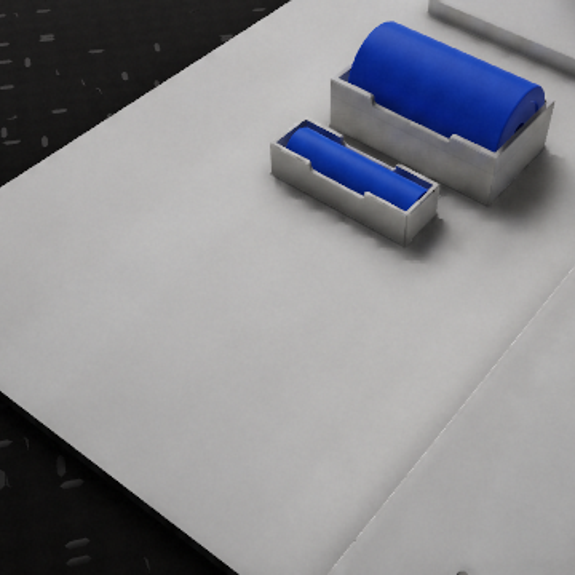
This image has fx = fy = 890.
(1) How long is the large blue cylinder at [476, 111] in actual size, in cm?
Solution: approximately 6.0 centimeters
(2) The large blue cylinder at [476, 111] width, in cm?
Solution: approximately 2.8 centimeters
(3) Camera-to-large blue cylinder at [476, 111] range, in cm?
Solution: approximately 28.0 centimeters
(4) What's the z-distance of the narrow blue cylinder at [403, 197] from the camera, in cm?
Solution: approximately 27.3 centimeters
